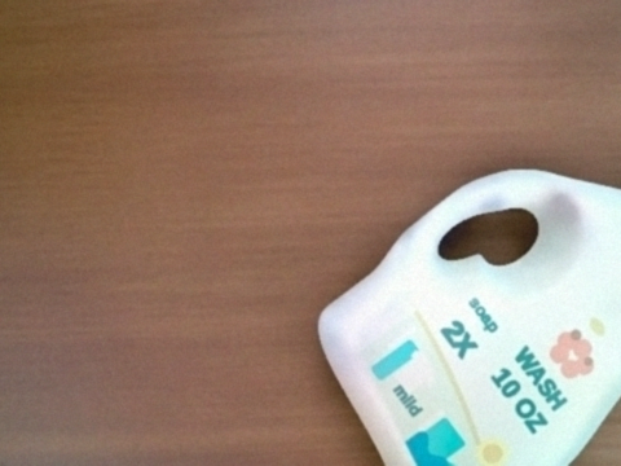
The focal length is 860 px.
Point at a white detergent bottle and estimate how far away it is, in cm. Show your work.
Location: (528, 347)
Edges: (436, 205), (620, 397)
Size in the image = sqrt((620 - 436)^2 + (397 - 205)^2) = 266 px
Physical size ≈ 5.7 cm
Distance from the camera = focal length * physical size / size in the image = 860 * 5.7 / 266 = 18.4 cm
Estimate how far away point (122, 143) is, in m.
0.212
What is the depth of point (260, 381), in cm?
21.4
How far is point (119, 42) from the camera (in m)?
0.211
